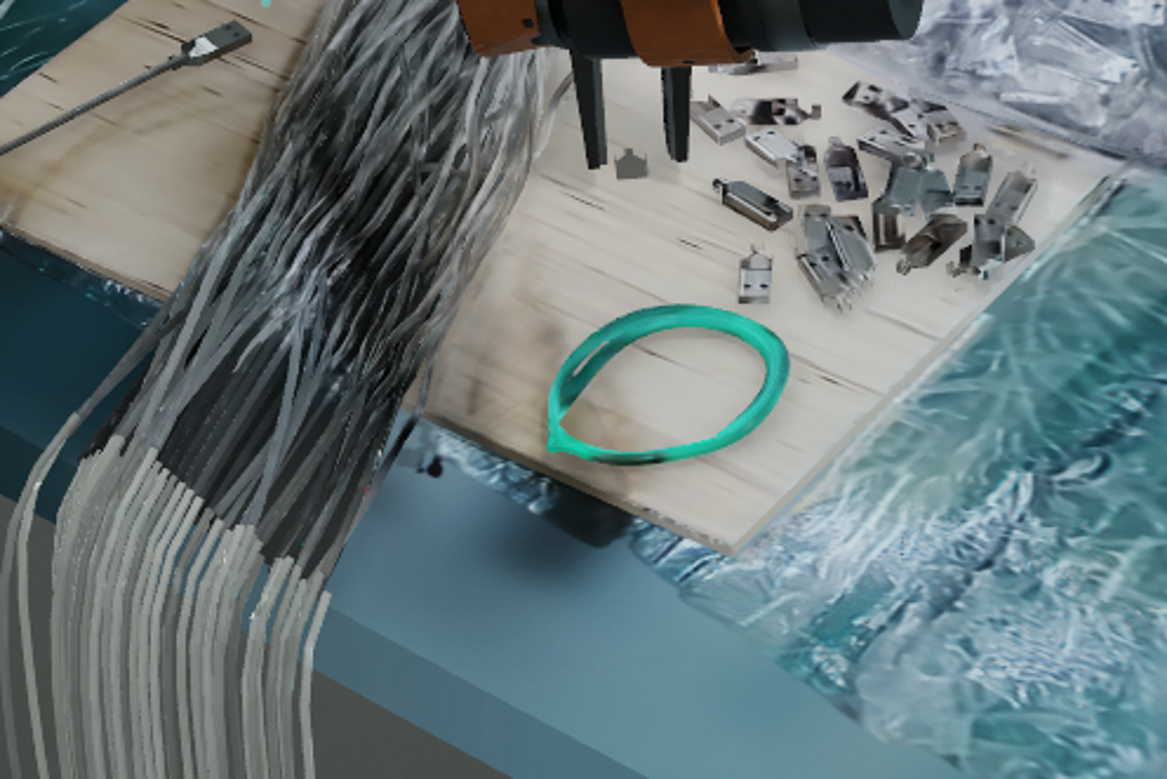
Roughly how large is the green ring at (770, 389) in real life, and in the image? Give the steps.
Actual size ~ 8.5 cm
Edge pixels: (552, 384), (785, 384)
Size in pixels = 785 - 552 = 233 px
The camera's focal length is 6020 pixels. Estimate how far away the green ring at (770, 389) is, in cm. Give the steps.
Depth = focal length * actual size / size in pixels = 6020 * 8.5 / 233 = 219.6 cm
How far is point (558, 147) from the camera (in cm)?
233.9
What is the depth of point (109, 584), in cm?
216.4
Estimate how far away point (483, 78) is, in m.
2.36
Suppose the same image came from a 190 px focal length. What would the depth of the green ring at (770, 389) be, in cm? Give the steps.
Depth = focal length * actual size / size in pixels = 190 * 8.5 / 233 = 6.9 cm
